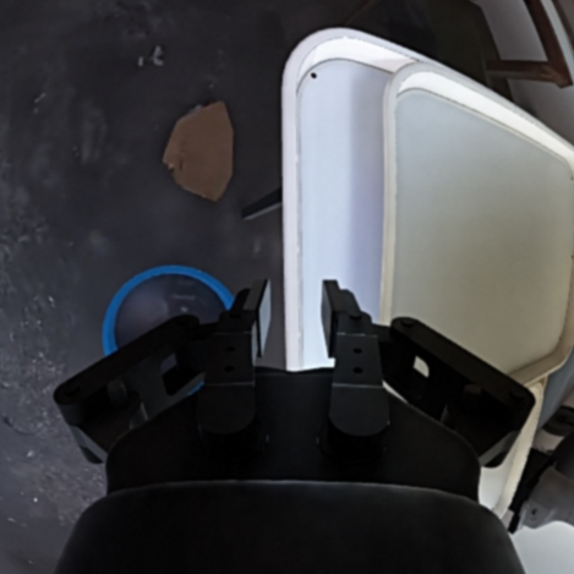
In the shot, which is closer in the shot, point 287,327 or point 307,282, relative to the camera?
point 287,327

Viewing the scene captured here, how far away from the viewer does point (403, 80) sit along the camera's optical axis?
206mm

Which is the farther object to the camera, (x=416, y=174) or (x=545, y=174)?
(x=545, y=174)

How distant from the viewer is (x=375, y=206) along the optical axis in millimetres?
244

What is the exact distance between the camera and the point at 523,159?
0.975ft

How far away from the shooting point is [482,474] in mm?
399

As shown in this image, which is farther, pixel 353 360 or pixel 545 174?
pixel 545 174

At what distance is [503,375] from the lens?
0.076m

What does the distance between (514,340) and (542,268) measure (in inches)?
4.30

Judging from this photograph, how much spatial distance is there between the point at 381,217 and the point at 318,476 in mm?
227

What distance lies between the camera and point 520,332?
0.340 meters

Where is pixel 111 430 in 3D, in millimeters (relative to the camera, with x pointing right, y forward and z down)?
(-45, 69, 37)

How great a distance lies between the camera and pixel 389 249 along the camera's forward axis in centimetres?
22.4

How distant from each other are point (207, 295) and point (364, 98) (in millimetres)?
584

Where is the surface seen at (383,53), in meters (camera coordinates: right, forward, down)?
(0.078, 0.205, -0.191)

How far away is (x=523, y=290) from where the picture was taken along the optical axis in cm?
32.8

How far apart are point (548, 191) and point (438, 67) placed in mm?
262
